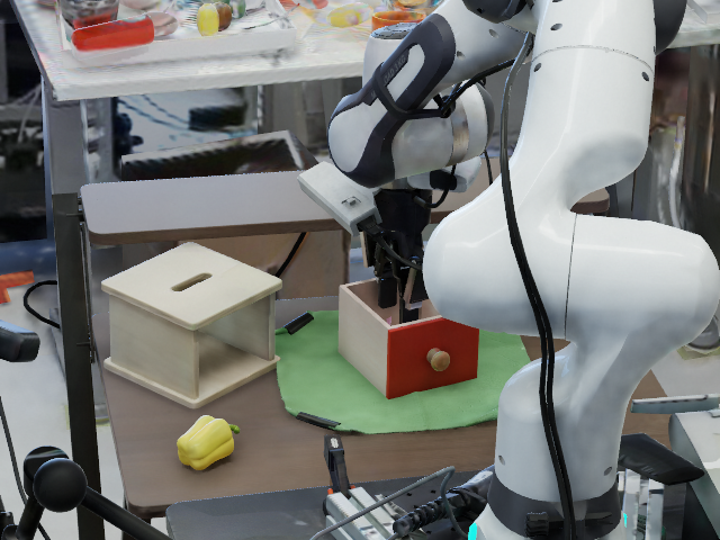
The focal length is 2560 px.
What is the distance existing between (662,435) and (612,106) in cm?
70.9

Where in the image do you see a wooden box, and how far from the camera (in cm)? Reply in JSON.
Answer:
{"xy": [209, 343], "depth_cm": 299.3}

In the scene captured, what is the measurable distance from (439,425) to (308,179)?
12.27 inches

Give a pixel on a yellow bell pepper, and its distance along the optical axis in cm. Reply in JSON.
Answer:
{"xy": [197, 439], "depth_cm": 273.8}

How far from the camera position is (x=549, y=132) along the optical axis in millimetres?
2213

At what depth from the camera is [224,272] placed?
9.616ft

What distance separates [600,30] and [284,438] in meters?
0.76

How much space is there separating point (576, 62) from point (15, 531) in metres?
0.69

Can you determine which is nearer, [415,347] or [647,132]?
[647,132]

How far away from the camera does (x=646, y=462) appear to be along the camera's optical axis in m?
2.48

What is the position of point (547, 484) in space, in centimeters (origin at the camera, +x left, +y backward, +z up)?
(-16.5, -224.8, -18.8)

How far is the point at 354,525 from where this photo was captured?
98.06 inches

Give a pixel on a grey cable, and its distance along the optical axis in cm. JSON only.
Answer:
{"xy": [451, 470], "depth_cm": 245.5}

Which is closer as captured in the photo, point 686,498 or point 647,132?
point 647,132

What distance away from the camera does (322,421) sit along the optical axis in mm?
2840

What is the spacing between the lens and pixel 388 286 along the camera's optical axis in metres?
2.96

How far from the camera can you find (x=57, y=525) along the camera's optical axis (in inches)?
156.08

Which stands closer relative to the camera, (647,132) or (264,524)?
(647,132)

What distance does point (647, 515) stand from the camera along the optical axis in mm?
2515

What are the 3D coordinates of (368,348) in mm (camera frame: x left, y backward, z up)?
(-10, -2915, -89)
